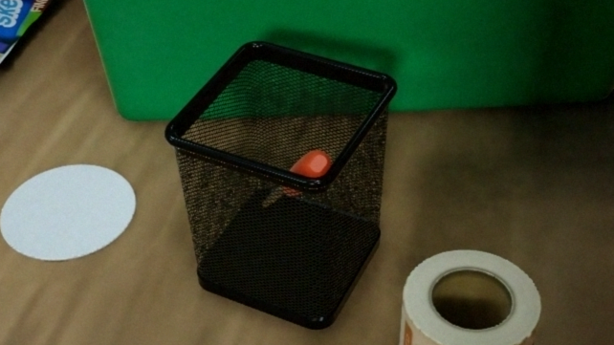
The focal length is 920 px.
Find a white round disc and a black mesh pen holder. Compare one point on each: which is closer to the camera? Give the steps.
White round disc: at (52, 199), depth ≈ 50.3 cm
Black mesh pen holder: at (242, 282), depth ≈ 44.9 cm
Depths: 44.9 < 50.3
Closer: black mesh pen holder
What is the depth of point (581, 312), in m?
0.42
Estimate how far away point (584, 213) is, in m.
0.47
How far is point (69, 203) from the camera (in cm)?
50.0
